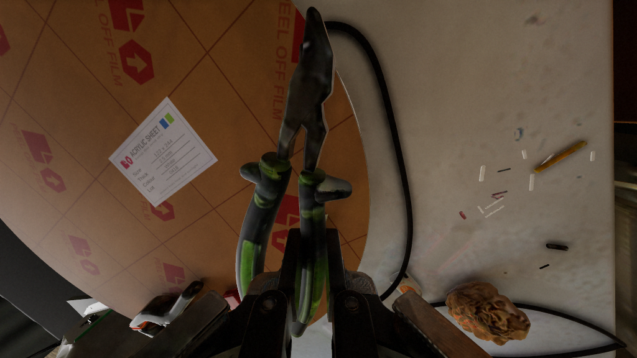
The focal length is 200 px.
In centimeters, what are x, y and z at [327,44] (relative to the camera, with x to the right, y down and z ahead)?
(0.3, -4.7, 6.8)

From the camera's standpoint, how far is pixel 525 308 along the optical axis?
0.27 meters

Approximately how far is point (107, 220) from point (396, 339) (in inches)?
12.63

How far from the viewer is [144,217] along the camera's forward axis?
219 millimetres

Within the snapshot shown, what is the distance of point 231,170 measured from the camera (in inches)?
6.97

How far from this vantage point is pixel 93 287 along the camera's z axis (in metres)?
0.29

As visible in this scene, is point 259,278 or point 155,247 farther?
point 155,247

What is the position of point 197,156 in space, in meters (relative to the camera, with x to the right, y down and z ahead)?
(-0.110, -0.020, 0.177)

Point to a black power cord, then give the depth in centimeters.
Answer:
[397,142], 21.2 centimeters

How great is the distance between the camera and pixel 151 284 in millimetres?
266

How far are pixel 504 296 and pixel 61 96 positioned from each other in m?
0.51

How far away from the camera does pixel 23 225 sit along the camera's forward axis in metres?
0.26

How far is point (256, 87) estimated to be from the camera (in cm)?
14.6

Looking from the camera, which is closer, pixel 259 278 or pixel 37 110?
pixel 259 278

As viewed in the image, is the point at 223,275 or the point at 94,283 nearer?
the point at 223,275

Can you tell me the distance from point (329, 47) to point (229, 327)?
0.324 feet

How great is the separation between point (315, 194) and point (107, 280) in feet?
1.26

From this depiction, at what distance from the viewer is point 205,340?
0.06 m

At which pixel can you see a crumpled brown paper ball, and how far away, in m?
[482,307], 0.232 m
